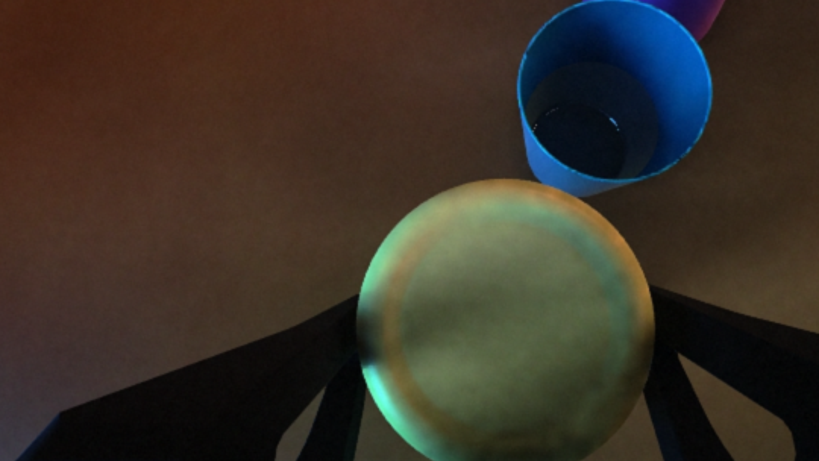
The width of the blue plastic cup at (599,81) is 8.4 centimeters.
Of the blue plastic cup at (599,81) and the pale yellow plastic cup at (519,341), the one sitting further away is the blue plastic cup.
